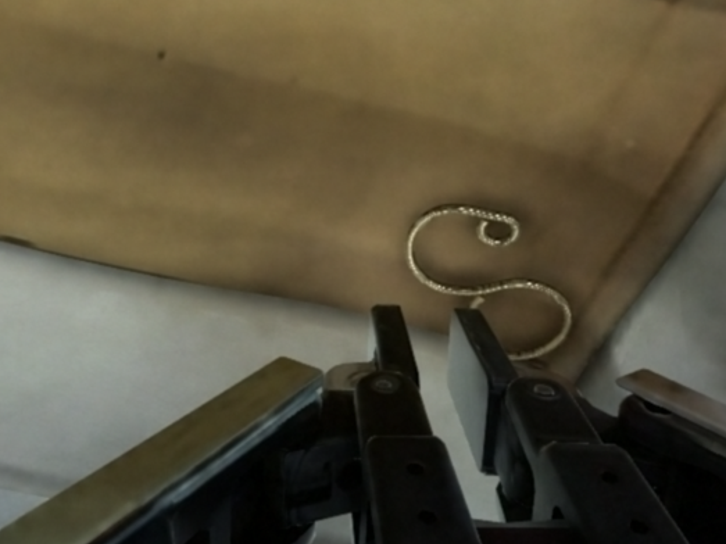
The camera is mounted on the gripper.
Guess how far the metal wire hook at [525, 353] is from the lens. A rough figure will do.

24 cm

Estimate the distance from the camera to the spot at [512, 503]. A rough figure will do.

13 cm

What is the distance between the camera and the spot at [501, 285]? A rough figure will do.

22 cm

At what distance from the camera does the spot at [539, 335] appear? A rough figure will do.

24 cm

